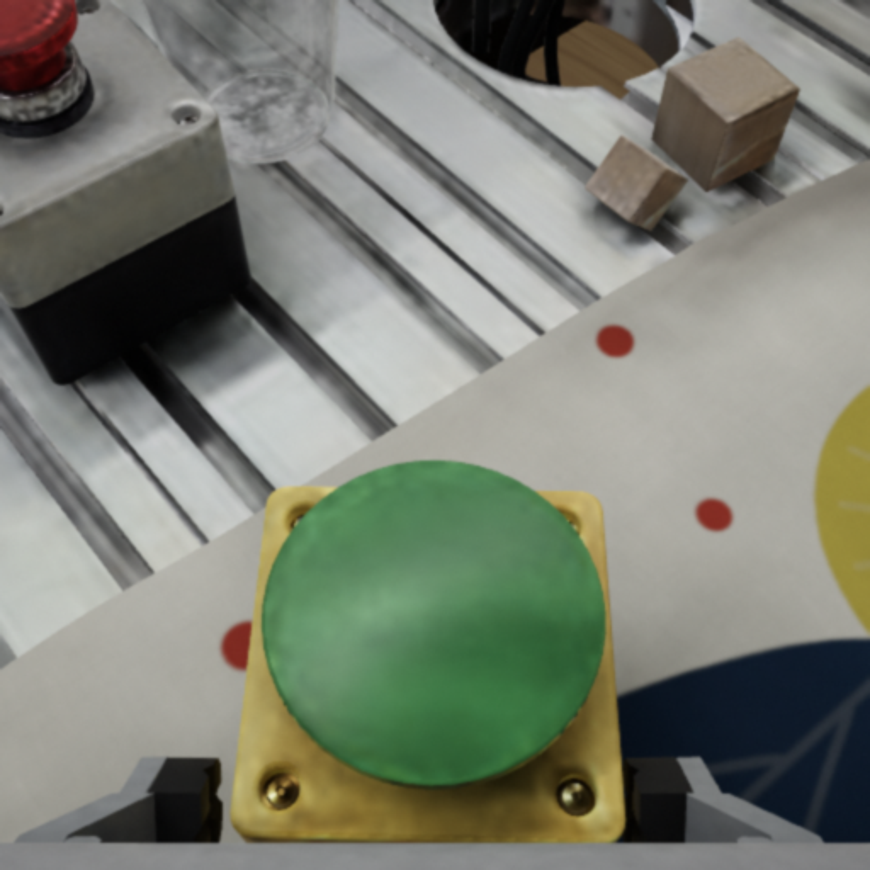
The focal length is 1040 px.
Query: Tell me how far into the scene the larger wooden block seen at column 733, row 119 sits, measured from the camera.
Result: 32.8 centimeters
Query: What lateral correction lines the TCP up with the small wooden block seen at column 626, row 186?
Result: right: 6.4 centimeters
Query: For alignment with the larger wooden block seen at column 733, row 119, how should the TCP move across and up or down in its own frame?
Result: right: 9.7 centimeters; up: 14.9 centimeters
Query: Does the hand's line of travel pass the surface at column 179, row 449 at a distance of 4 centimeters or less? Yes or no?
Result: no
